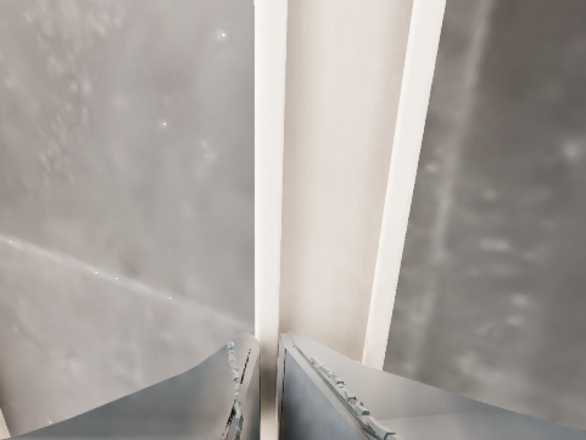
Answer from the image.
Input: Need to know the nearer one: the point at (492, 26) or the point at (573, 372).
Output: the point at (492, 26)
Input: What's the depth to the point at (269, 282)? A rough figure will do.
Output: 8 cm
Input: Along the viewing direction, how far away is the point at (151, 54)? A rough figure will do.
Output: 14 cm
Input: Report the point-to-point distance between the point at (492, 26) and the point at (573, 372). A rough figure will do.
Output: 8 cm
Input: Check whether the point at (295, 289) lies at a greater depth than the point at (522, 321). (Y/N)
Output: N
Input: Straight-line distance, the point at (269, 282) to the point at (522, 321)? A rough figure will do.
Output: 8 cm
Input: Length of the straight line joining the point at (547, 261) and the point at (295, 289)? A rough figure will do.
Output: 6 cm
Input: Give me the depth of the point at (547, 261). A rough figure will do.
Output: 13 cm
